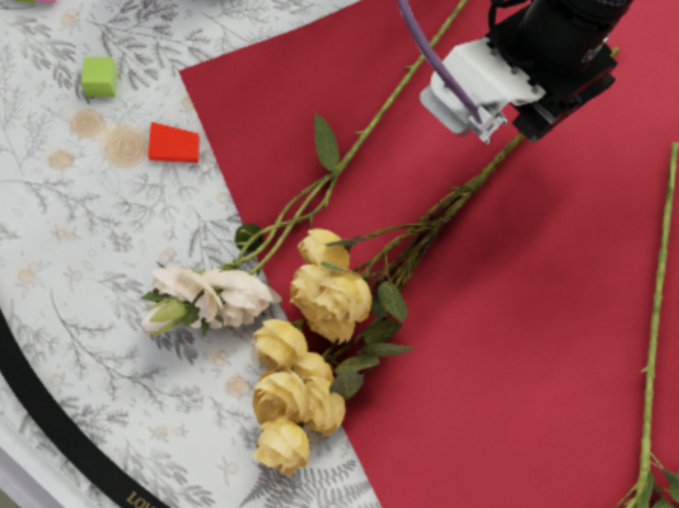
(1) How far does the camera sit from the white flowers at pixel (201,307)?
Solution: 110.6 centimeters.
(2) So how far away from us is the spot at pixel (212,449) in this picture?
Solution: I'd estimate 112.5 centimeters.
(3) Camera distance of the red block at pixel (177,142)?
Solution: Approximately 121.8 centimeters.
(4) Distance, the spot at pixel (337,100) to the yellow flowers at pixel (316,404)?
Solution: Approximately 28.4 centimeters.
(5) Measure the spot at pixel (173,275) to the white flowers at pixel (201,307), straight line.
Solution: approx 3.3 centimeters
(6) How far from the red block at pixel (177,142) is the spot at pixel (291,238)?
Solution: Estimated: 12.8 centimeters.
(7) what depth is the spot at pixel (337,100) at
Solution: Close to 123.5 centimeters.
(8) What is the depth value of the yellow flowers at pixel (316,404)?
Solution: I'd say 108.5 centimeters.
